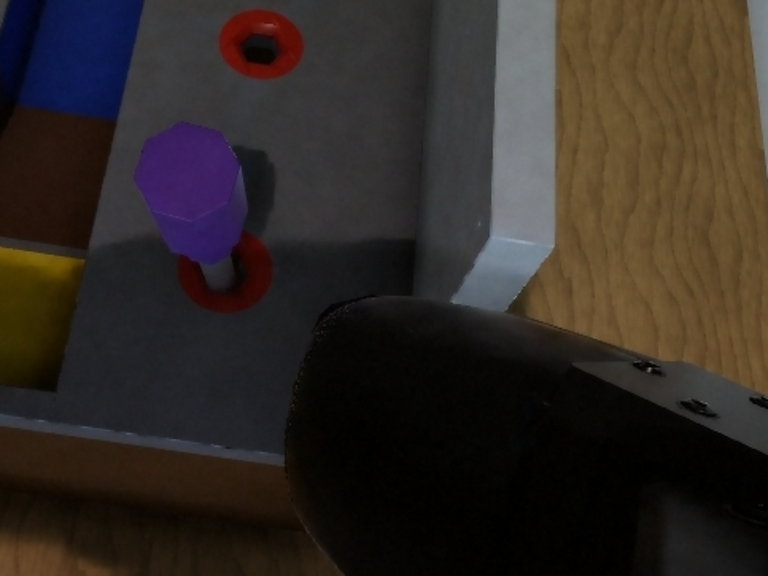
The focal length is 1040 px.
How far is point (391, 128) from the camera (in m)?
0.225
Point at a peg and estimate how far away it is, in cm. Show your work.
Location: (167, 177)
Endpoints: (159, 231), (244, 188)
Span in the image = sqrt((244 - 159)**2 + (231 - 188)**2) = 95 px
True span ~ 1.4 cm
Depth = focal length * true span / span in the image = 1040 * 1.4 / 95 = 15.3 cm
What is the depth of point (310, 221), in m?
0.213
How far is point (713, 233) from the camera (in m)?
0.301
